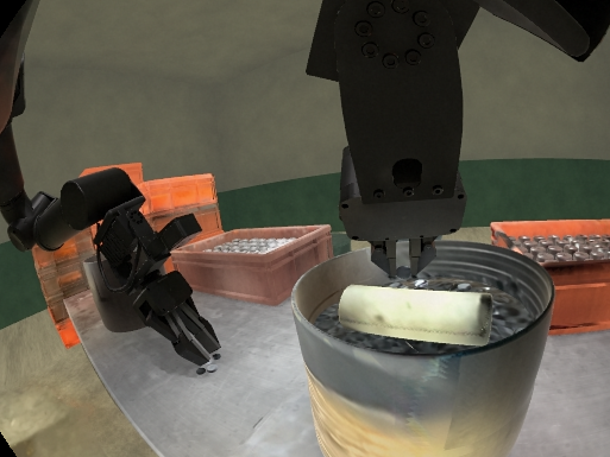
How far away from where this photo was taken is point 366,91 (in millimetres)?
74

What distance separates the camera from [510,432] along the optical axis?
0.102 m

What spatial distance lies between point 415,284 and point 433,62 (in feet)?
0.801

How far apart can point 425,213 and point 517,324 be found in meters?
0.133

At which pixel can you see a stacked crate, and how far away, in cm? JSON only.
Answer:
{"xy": [52, 300], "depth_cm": 69.3}

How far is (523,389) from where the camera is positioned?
0.325 ft

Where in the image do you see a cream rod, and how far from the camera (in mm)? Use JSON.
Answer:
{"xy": [373, 308], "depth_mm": 177}

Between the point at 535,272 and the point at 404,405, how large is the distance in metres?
0.159

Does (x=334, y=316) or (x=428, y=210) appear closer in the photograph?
(x=428, y=210)

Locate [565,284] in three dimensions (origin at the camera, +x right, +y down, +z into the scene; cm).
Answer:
(35.0, 7.4, 22.4)

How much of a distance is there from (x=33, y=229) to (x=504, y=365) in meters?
0.674

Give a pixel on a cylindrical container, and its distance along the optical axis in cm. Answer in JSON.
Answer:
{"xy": [444, 416], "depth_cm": 9.9}

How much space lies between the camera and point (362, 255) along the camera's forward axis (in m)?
0.292

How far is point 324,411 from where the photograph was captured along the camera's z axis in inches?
6.27

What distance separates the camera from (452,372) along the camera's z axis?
9.5cm

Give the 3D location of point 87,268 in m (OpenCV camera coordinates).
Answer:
(-0.492, 0.085, 0.447)

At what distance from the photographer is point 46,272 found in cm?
68.6

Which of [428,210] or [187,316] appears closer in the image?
[428,210]

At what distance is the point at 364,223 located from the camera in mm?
164

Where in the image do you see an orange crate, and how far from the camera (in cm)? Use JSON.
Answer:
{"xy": [170, 192], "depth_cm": 82.4}

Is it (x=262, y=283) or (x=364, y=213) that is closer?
(x=364, y=213)
